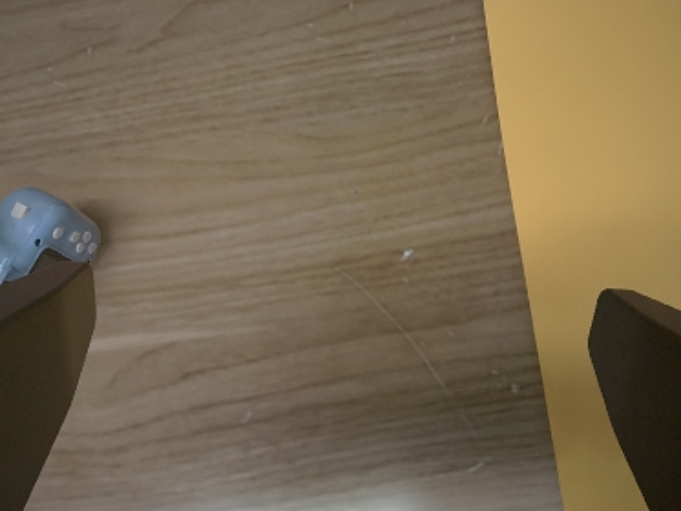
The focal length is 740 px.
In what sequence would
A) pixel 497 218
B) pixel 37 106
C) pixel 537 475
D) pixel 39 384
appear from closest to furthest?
1. pixel 39 384
2. pixel 537 475
3. pixel 497 218
4. pixel 37 106

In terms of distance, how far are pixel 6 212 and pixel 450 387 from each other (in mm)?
198

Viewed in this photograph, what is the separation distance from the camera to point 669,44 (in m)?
0.35

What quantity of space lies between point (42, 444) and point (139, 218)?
0.26 meters

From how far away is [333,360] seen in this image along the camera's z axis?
0.32 m

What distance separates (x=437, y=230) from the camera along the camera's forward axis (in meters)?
0.34

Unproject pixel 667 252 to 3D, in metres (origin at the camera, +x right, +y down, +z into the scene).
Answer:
(0.140, -0.001, 0.327)

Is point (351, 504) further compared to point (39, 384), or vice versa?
point (351, 504)

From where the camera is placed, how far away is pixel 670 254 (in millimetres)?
327

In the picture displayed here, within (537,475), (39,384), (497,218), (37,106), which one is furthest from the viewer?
(37,106)

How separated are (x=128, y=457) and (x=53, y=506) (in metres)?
0.04

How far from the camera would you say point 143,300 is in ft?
1.10

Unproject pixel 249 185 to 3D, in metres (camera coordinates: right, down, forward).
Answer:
(-0.043, -0.033, 0.347)

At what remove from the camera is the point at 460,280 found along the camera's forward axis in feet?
1.08

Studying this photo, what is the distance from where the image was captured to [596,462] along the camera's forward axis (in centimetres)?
30.7

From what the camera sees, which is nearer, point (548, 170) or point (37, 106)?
point (548, 170)

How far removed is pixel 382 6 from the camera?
367mm

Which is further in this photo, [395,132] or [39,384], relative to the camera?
[395,132]

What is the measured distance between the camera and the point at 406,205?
13.40 inches

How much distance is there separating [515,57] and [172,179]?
6.75 inches

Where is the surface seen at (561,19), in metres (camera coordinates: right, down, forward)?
(0.104, -0.111, 0.355)

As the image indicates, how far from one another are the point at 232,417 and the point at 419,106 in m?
0.17

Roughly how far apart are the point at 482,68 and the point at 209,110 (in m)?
0.13
